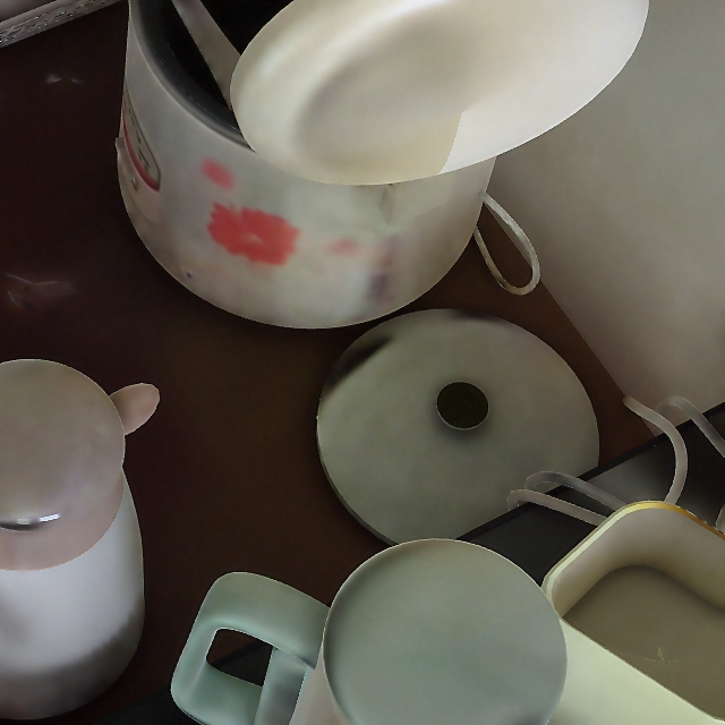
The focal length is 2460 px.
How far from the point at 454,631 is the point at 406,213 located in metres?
0.353

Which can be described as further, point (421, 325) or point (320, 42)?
point (421, 325)

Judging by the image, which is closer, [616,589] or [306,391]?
[616,589]

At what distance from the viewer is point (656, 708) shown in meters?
1.375

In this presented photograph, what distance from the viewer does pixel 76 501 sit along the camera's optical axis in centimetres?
135.6

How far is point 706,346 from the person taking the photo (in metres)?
1.657

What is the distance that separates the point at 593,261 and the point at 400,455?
0.222m

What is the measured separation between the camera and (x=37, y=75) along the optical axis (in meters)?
1.786

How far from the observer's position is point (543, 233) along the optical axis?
70.68 inches

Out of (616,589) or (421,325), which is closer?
(616,589)

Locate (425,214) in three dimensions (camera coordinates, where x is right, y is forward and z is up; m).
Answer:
(0.041, 1.595, 0.096)

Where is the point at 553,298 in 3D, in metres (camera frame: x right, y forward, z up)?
(0.136, 1.748, 0.046)

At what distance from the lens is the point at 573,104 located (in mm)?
1436

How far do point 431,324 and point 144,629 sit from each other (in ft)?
0.975

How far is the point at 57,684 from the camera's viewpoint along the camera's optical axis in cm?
150.3

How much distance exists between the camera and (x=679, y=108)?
61.40 inches

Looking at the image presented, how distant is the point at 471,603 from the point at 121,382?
0.449m

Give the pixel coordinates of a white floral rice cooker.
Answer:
[323, 151]

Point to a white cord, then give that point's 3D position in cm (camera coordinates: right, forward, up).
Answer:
(681,465), at (20.0, 154.3, -6.4)
